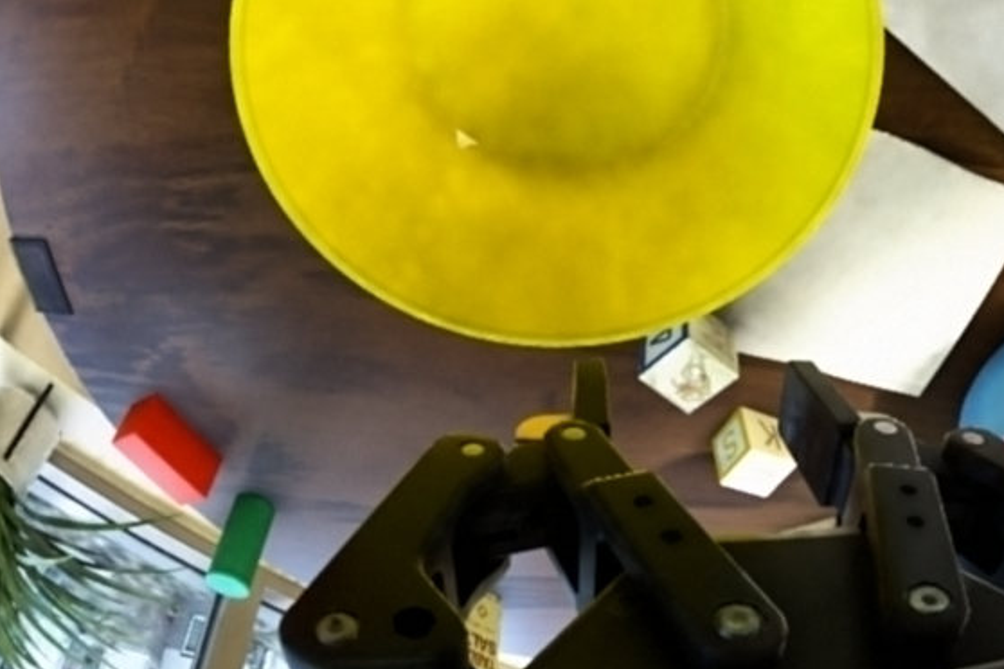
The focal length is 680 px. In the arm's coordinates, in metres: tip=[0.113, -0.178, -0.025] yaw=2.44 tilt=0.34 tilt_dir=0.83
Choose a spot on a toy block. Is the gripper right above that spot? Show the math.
Toy block: pixel (736, 452)
Going straight down, the gripper lands at: (667, 258)
Gap right in the image ≈ 0.053 m
Gap up in the image ≈ -0.126 m
Image right, in the arm's axes = (cos(yaw), sin(yaw)) = (cos(2.44), sin(2.44)) = (-0.764, 0.645)
Image up, in the arm's axes = (-sin(yaw), cos(yaw)) = (-0.645, -0.764)
Move = gap right × image right + gap up × image up = 0.053 × (-0.764, 0.645) + (-0.126) × (-0.645, -0.764) = (0.041, 0.130) m
New position = tip + move = (0.113, -0.178) + (0.041, 0.130) = (0.154, -0.048) m
Length of the move = √(0.041² + 0.130²) = 0.136 m
Lined up (within 0.02 m)? 0.136 ≥ 0.02, so no
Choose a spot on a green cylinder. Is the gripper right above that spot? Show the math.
Green cylinder: pixel (225, 561)
Going straight down, the gripper lands at: (667, 258)
Gap right in the image ≈ -0.230 m
Gap up in the image ≈ -0.207 m
Image right, in the arm's axes = (cos(yaw), sin(yaw)) = (cos(2.44), sin(2.44)) = (-0.764, 0.645)
Image up, in the arm's axes = (-sin(yaw), cos(yaw)) = (-0.645, -0.764)
Move = gap right × image right + gap up × image up = -0.230 × (-0.764, 0.645) + (-0.207) × (-0.645, -0.764) = (0.309, 0.010) m
New position = tip + move = (0.113, -0.178) + (0.309, 0.010) = (0.422, -0.168) m
Length of the move = √(0.309² + 0.010²) = 0.309 m
Lined up (within 0.02 m)? 0.309 ≥ 0.02, so no
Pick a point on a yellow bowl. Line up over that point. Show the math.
Yellow bowl: pixel (544, 40)
Going straight down, the gripper lands at: (667, 258)
Gap right in the image ≈ -0.043 m
Gap up in the image ≈ 0.060 m
Image right, in the arm's axes = (cos(yaw), sin(yaw)) = (cos(2.44), sin(2.44)) = (-0.764, 0.645)
Image up, in the arm's axes = (-sin(yaw), cos(yaw)) = (-0.645, -0.764)
Move = gap right × image right + gap up × image up = -0.043 × (-0.764, 0.645) + 0.060 × (-0.645, -0.764) = (-0.006, -0.074) m
New position = tip + move = (0.113, -0.178) + (-0.006, -0.074) = (0.107, -0.252) m
Length of the move = √((-0.006)² + (-0.074)²) = 0.074 m
Lined up before moving (within 0.02 m)? 0.074 ≥ 0.02, so no
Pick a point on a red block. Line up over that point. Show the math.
Red block: pixel (193, 475)
Going straight down, the gripper lands at: (667, 258)
Gap right in the image ≈ -0.243 m
Gap up in the image ≈ -0.162 m
Image right, in the arm's axes = (cos(yaw), sin(yaw)) = (cos(2.44), sin(2.44)) = (-0.764, 0.645)
Image up, in the arm's axes = (-sin(yaw), cos(yaw)) = (-0.645, -0.764)
Move = gap right × image right + gap up × image up = -0.243 × (-0.764, 0.645) + (-0.162) × (-0.645, -0.764) = (0.290, -0.033) m
New position = tip + move = (0.113, -0.178) + (0.290, -0.033) = (0.403, -0.211) m
Length of the move = √(0.290² + (-0.033)²) = 0.292 m
Lined up before moving (within 0.02 m)? 0.292 ≥ 0.02, so no
